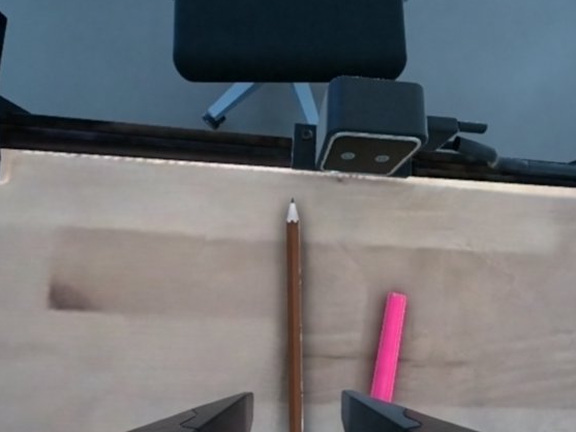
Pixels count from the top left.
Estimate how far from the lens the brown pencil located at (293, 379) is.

0.143 m

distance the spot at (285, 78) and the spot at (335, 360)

0.569 m

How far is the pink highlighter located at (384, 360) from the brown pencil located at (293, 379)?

0.051 m

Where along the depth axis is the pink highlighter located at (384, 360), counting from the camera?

0.145 m

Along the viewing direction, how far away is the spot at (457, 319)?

0.158 m

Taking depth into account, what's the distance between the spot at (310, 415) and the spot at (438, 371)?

0.080 m

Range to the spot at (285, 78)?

0.579 m

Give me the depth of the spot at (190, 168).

0.165 m

